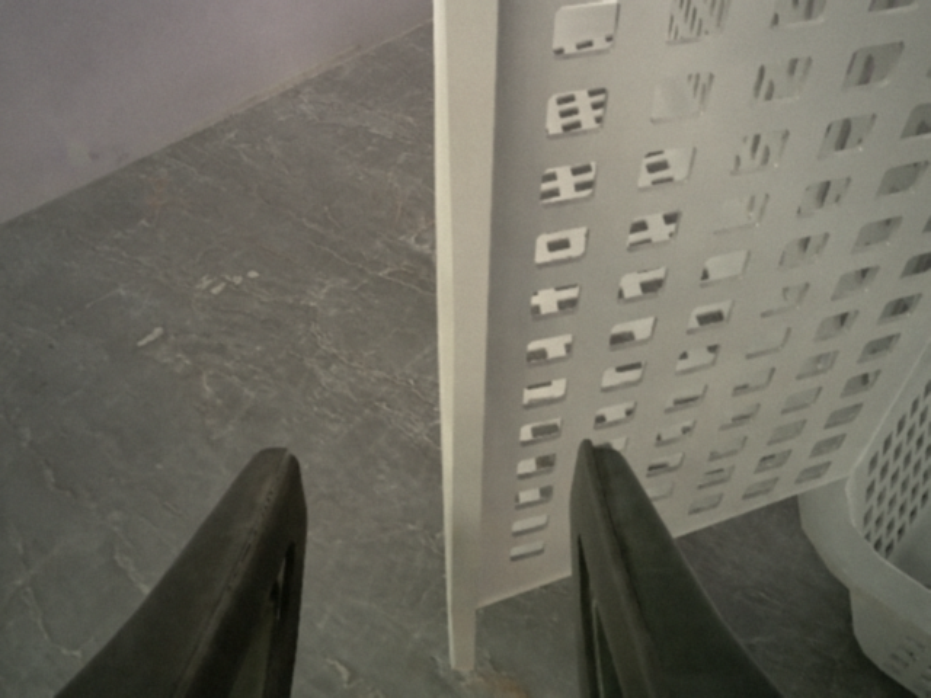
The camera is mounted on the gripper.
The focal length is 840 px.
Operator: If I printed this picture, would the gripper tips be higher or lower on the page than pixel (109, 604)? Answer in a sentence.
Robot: In the picture, the gripper tips appear higher than pixel (109, 604).
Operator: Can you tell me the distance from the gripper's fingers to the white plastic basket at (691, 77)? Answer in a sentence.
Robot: The white plastic basket at (691, 77) sits 263 mm from the gripper's fingertips.
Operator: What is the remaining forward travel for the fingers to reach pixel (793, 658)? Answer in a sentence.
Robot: Along the gripper's pointing direction, pixel (793, 658) lies ahead of the fingertips by 82 mm.
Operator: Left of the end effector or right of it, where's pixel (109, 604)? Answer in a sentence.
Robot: To center on pixel (109, 604), the arm must translate left.
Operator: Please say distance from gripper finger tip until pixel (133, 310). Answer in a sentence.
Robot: The distance separating pixel (133, 310) from the fingertips is 425 mm.
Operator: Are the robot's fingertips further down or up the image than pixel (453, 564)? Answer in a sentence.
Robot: In the image, the robot's fingertips appear further up.
